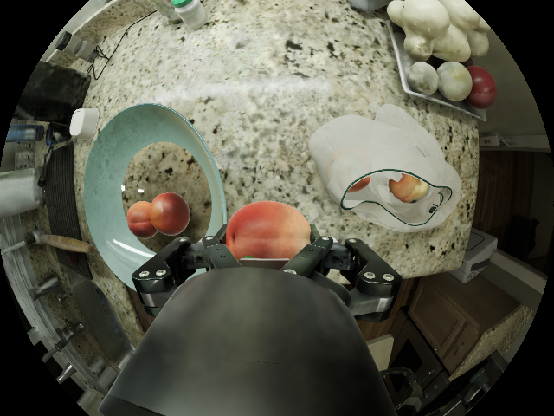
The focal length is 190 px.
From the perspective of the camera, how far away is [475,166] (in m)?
0.267

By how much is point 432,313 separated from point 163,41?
1910mm

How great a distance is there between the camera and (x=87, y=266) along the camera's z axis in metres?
0.363

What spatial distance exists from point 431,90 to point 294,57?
0.241m

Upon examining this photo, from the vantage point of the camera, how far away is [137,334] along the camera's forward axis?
41.0 cm

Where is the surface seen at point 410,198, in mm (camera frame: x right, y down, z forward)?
(205, -15, 246)

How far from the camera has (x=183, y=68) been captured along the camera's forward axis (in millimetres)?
264

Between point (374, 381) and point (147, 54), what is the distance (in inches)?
20.79

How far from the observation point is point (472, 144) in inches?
10.14

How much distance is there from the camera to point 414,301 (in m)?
1.178

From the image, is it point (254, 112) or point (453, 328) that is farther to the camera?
point (453, 328)

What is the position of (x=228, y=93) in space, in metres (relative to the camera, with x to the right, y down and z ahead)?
(-0.080, -0.190, 0.274)

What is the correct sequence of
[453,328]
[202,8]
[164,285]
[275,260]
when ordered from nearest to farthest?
[164,285] → [275,260] → [202,8] → [453,328]

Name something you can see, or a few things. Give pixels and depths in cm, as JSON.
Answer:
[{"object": "red fruit", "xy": [170, 219], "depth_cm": 25.0}, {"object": "small white jar", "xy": [190, 16], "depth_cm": 20.1}, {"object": "small white tub", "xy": [85, 127], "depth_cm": 25.9}, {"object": "wooden-handled utensil", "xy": [74, 243], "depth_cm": 30.7}, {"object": "white bag", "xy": [353, 147], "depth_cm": 20.9}, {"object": "black ribbed slab", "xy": [63, 161], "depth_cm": 29.9}]

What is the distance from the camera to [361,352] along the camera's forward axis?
32 mm

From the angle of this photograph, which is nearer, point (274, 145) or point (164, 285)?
point (164, 285)

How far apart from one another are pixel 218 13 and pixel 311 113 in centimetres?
30.3

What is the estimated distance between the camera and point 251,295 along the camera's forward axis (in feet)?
0.130
